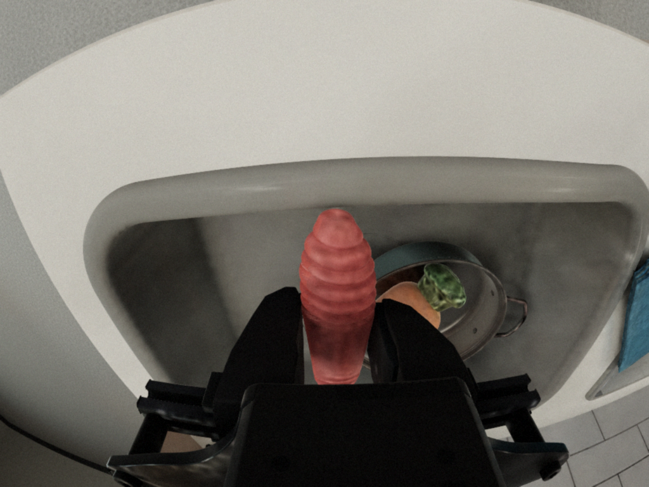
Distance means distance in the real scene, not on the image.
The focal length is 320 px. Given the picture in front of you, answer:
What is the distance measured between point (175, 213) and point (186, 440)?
0.642ft

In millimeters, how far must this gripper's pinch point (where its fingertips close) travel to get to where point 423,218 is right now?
86

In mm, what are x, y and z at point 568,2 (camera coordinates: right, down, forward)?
(634, -626, 487)

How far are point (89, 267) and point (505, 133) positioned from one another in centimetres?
15.2

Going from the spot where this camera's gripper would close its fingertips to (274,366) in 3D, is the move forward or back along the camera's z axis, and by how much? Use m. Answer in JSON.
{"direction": "back", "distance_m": 0.040}

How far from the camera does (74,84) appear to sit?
7.0 centimetres

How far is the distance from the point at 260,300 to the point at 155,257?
83mm

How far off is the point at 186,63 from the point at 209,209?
0.139ft

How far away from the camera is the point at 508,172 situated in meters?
0.080

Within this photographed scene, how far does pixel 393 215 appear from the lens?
0.547 feet

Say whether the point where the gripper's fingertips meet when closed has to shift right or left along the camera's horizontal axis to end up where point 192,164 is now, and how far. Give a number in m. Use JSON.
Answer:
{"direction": "left", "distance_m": 0.043}

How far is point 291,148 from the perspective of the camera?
8.4 cm

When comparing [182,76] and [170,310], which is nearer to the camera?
[182,76]

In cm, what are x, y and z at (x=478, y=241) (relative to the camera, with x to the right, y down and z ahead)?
(9.1, -0.1, 17.4)

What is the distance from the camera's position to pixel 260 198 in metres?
0.086

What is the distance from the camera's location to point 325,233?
8.2 cm

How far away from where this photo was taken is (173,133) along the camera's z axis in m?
0.081

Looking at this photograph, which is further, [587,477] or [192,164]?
[587,477]

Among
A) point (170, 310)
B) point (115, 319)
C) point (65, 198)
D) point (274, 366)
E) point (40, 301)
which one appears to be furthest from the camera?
point (40, 301)

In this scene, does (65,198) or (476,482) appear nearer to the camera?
(476,482)

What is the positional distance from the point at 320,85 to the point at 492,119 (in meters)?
0.049

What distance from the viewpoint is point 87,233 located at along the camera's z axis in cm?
9.4

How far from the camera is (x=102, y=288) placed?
0.108m

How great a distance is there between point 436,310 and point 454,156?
105mm

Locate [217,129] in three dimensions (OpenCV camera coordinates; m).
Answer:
(-0.029, -0.031, 0.081)

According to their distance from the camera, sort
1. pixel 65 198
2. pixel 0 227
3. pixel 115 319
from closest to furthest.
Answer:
pixel 65 198, pixel 115 319, pixel 0 227

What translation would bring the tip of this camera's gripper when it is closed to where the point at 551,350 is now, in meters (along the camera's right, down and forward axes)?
(0.133, 0.039, 0.045)
